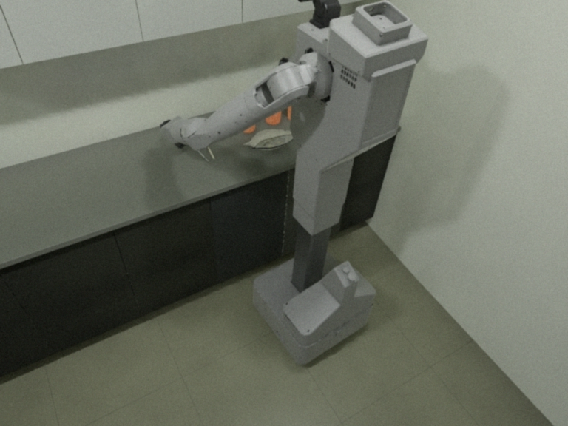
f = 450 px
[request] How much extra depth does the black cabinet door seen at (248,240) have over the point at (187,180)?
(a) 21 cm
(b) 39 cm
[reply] b
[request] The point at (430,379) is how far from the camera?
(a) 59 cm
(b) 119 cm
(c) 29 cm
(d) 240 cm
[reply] d
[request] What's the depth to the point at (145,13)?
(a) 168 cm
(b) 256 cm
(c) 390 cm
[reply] a
